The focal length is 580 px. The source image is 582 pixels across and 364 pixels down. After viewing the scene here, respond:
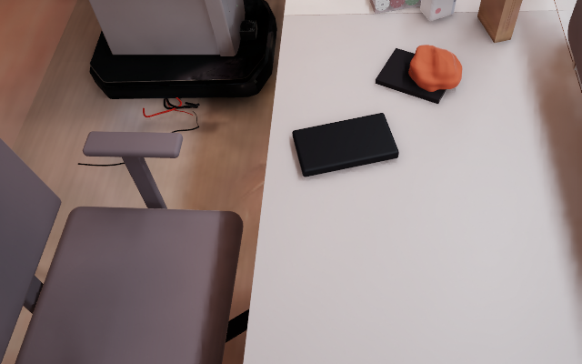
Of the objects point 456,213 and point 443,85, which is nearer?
point 456,213

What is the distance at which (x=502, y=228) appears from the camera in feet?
3.699

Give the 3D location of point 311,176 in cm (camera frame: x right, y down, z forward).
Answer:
(4.4, -1.1, 123.5)

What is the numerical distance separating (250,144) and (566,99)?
1240 mm

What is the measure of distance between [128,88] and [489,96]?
5.149 feet

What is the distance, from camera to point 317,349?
3.339 ft

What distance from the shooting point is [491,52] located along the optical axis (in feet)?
4.622

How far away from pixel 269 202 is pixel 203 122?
4.018ft

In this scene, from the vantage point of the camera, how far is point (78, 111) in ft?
8.028

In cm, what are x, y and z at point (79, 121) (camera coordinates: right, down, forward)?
(-87.9, -25.1, 241.3)

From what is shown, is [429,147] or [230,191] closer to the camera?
[429,147]

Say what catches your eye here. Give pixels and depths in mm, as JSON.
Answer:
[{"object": "black case", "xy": [356, 138], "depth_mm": 1254}, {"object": "dark notebook", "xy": [399, 67], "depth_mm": 1382}]

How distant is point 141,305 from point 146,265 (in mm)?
105

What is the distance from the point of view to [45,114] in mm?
2453

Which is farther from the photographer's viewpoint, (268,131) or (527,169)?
(268,131)

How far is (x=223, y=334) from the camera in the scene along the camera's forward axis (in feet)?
4.376

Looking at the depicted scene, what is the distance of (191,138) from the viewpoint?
7.577ft

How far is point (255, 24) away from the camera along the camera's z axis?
241.7 cm
